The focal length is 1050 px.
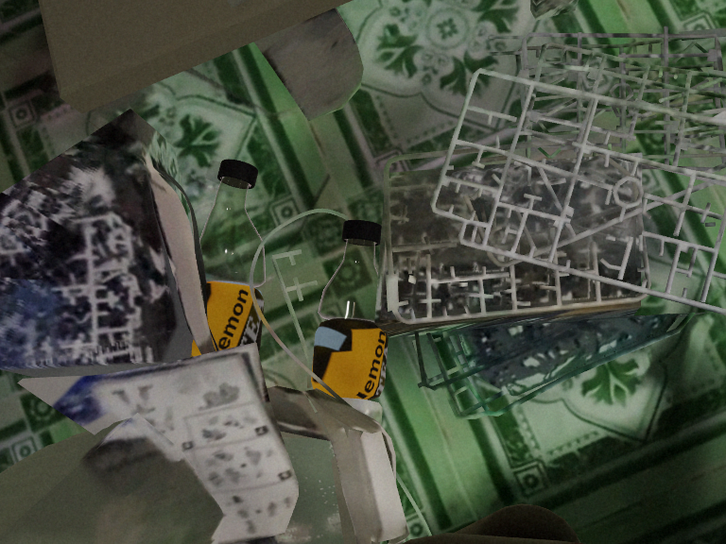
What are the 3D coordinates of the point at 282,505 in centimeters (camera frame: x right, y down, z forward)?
(-6.8, 19.8, 88.9)

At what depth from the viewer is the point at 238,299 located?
0.967 m

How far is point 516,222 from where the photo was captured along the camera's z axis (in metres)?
0.905

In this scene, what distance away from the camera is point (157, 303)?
91.9 centimetres

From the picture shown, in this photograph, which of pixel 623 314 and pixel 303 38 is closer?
pixel 303 38

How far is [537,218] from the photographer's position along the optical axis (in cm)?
90.3

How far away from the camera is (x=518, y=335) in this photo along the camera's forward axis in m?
0.940

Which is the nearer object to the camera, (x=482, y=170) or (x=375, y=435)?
(x=375, y=435)

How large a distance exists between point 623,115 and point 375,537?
462mm

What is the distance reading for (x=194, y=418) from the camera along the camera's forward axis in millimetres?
840

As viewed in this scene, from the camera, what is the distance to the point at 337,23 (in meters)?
0.838

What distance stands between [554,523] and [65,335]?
714 millimetres

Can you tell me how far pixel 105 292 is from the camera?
92.3cm

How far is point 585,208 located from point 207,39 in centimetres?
35.3

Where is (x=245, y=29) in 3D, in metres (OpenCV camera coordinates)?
(-0.085, -0.175, 0.762)

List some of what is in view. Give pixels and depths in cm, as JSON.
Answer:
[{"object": "mottled packaging", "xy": [104, 216], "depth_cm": 93.8}]

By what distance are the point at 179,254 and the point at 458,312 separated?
24.9 centimetres

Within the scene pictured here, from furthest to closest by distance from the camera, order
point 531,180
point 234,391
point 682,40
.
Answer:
point 682,40 → point 531,180 → point 234,391
